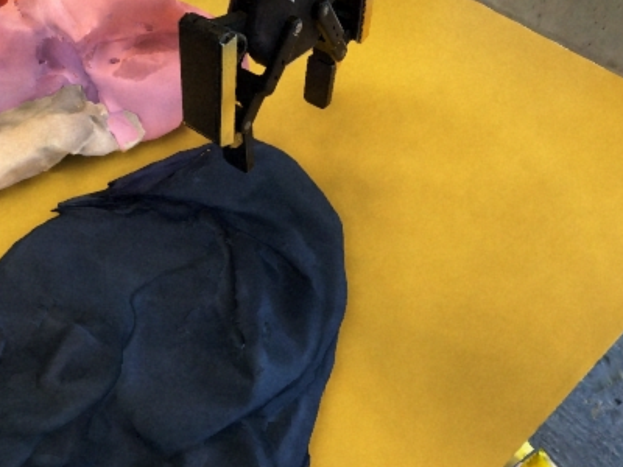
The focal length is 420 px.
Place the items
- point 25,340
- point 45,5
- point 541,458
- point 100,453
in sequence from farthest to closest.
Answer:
point 541,458 → point 45,5 → point 25,340 → point 100,453

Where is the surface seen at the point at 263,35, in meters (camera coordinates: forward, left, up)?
(0.219, 0.026, 0.102)

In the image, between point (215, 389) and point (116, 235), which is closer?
point (215, 389)

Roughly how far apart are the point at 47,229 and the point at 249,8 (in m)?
0.199

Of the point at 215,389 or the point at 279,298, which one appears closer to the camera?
the point at 215,389

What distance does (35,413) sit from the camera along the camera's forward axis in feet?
0.660

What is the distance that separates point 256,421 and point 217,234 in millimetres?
127

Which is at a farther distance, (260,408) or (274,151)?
(274,151)

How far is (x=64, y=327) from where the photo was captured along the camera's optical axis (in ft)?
0.769

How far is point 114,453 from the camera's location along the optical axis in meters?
0.204

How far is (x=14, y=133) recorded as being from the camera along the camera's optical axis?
0.957 ft

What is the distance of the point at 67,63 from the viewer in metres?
0.316

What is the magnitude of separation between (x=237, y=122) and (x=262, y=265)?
92 mm

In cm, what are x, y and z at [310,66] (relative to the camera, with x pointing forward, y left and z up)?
(31.4, 0.3, 12.2)

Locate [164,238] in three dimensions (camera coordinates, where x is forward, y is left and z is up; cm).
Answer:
(28.3, 10.3, -0.4)

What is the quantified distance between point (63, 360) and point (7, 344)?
39 mm

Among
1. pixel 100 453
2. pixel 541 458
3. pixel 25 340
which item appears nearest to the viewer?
pixel 100 453

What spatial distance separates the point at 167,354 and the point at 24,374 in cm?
7.7

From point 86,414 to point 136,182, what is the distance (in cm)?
16.2

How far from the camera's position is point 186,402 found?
22.1cm

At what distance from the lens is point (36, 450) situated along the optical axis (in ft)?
0.638

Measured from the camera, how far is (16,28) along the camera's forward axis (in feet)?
0.901

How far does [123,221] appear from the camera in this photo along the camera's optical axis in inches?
11.27
